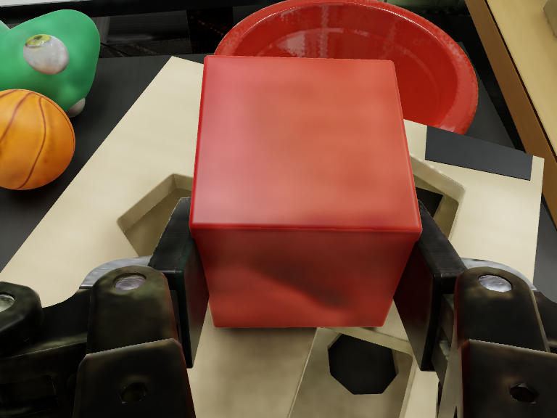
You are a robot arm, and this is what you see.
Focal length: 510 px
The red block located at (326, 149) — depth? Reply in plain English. 10.8 centimeters or so.
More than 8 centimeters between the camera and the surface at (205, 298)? yep
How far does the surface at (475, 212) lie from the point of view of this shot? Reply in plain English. That's 16.0 centimeters.
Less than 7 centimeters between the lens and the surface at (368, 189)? nope
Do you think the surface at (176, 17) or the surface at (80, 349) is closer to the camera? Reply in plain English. the surface at (80, 349)
